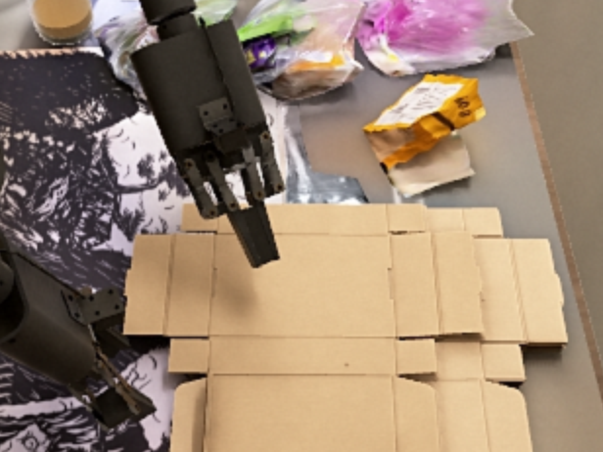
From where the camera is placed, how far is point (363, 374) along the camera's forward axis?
820mm

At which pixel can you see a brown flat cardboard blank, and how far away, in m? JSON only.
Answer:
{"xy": [316, 384], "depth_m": 0.814}

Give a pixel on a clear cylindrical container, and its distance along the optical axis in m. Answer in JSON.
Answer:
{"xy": [65, 14], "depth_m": 1.081}

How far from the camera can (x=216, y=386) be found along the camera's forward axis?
812 millimetres

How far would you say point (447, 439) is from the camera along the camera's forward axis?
2.585 ft

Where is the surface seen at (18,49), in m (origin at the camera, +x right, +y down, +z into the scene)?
(-0.350, -0.216, 1.118)

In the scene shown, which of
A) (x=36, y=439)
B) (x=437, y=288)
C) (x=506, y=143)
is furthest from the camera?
(x=506, y=143)

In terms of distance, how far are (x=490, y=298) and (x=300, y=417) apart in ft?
0.756

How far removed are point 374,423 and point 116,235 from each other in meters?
0.350

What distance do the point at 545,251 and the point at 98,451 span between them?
487 millimetres

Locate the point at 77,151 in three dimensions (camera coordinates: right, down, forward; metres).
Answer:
(-0.255, -0.083, 1.016)

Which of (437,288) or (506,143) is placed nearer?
(437,288)

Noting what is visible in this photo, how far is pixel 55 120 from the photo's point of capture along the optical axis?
1.044m

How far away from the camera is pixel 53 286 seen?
27.03 inches

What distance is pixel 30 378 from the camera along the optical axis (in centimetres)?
84.4

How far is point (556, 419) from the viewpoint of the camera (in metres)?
0.829

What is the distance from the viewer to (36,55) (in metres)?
1.107

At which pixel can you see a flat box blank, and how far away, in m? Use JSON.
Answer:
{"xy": [533, 300], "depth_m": 0.877}

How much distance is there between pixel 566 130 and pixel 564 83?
0.096m
